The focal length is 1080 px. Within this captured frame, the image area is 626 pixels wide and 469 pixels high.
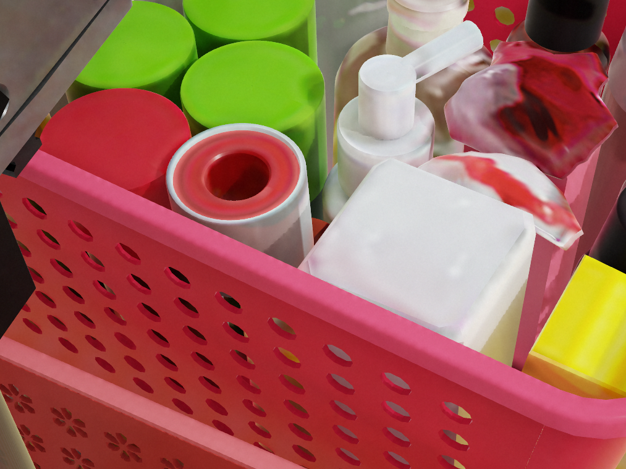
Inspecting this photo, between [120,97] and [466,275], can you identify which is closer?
[466,275]

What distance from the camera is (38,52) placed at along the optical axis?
15.1 cm

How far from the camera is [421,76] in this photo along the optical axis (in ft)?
0.950

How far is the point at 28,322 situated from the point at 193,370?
0.280 feet

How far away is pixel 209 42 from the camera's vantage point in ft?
1.074

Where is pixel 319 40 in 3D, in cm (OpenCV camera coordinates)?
(0.2, -7.1, 39.4)

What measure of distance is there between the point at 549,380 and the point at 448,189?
0.168 ft

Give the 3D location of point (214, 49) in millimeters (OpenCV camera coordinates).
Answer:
(-30, -56, 328)

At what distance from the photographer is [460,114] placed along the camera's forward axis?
28.8 cm

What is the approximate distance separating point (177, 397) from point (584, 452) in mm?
151

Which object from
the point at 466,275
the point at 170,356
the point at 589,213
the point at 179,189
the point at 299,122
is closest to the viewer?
the point at 466,275

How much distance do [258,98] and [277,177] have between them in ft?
0.120

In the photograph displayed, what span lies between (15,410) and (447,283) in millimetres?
150

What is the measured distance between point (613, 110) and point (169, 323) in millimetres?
149

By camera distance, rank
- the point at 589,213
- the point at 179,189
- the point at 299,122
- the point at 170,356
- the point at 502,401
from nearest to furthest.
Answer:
1. the point at 502,401
2. the point at 179,189
3. the point at 299,122
4. the point at 170,356
5. the point at 589,213

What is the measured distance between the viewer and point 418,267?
0.247 metres

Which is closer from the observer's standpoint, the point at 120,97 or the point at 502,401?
the point at 502,401

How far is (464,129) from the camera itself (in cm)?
28.8

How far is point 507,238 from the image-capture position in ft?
0.825

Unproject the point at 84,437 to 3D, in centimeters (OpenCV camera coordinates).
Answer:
(-6.6, 5.9, 31.6)

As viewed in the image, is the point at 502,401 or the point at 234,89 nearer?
the point at 502,401

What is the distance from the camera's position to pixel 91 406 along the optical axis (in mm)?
302

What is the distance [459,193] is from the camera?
10.27 inches
